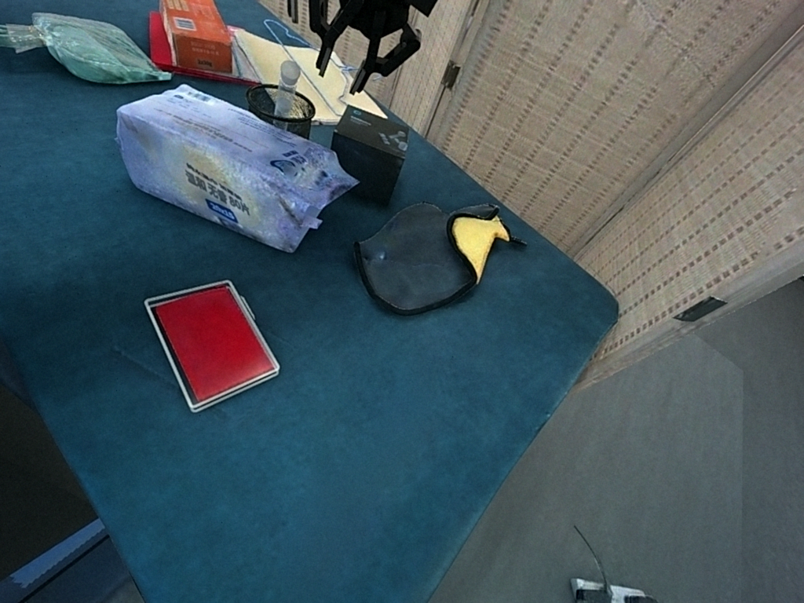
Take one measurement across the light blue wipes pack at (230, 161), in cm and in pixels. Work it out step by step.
Actual span ≈ 13.9 cm
Opposite edges: (206, 218), (252, 114)
Span in pixels = √((252 - 206)² + (218 - 114)²) = 114 px
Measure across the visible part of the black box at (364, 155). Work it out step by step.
Actual span ≈ 13.2 cm
Opposite edges: (351, 193), (379, 116)
Span in pixels = √((379 - 351)² + (193 - 116)²) = 82 px
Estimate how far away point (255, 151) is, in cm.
39.0
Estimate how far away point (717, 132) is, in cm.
65.7
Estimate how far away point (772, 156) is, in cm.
48.7
